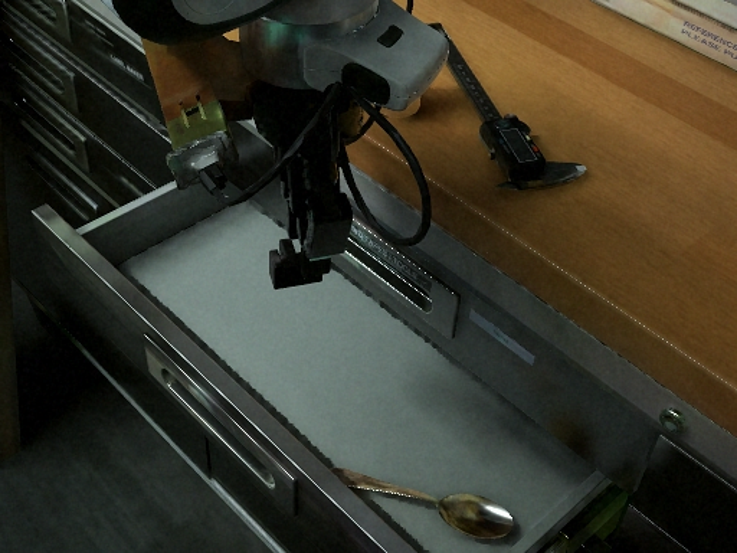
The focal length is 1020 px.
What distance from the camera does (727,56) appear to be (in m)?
0.890

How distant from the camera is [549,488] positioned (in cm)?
86.2

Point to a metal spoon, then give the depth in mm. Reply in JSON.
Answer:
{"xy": [462, 519], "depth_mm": 833}

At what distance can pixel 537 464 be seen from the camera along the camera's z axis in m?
0.879

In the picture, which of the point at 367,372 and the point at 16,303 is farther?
the point at 16,303

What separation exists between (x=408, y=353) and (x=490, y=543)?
0.685 feet

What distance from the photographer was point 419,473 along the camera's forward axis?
0.866m

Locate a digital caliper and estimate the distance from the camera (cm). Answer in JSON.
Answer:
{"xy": [510, 138], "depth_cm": 78.3}

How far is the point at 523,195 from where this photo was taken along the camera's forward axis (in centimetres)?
75.8

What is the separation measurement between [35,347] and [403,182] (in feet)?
4.124

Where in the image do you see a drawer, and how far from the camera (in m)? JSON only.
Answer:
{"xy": [104, 162], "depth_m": 1.205}

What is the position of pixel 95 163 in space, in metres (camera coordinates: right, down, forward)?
(-0.328, -0.136, 1.227)

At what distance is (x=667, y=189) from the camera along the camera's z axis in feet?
2.530

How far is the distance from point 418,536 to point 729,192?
362mm

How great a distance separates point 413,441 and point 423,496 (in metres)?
0.066

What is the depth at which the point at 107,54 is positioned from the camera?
1.082m

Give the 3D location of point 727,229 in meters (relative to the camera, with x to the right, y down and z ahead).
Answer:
(0.261, -0.034, 0.741)

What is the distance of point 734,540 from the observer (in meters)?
0.696

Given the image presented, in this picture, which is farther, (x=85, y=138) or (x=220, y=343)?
(x=85, y=138)

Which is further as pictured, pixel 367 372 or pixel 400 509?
pixel 367 372
